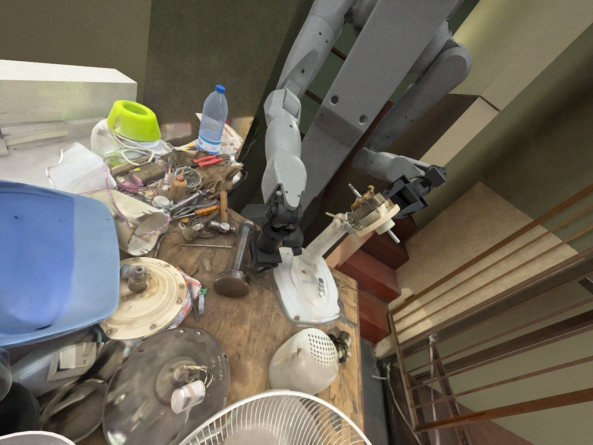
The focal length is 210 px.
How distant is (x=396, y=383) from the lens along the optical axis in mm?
1409

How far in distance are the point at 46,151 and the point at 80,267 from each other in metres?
0.607

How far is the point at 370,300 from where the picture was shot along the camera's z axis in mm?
1734

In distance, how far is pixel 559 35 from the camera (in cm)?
58.8

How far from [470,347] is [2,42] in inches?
102.39

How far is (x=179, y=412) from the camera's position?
0.942 ft

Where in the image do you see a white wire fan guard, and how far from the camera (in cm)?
(212,419), 28.7 cm

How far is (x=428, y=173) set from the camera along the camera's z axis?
503mm

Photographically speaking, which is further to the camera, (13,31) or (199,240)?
(13,31)

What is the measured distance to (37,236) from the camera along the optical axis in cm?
32.4

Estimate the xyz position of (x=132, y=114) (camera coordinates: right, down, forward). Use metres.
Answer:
(-0.509, -0.334, 0.663)

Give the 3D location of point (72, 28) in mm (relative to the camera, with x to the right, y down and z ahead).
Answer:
(-906, -786, 866)

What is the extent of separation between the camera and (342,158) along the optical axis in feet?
2.926

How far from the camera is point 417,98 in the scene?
0.780m

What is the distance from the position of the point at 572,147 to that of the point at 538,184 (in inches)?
9.10

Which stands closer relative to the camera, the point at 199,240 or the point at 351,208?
the point at 351,208

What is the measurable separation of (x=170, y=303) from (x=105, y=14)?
1.134 meters

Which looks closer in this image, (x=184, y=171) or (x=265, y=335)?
(x=265, y=335)
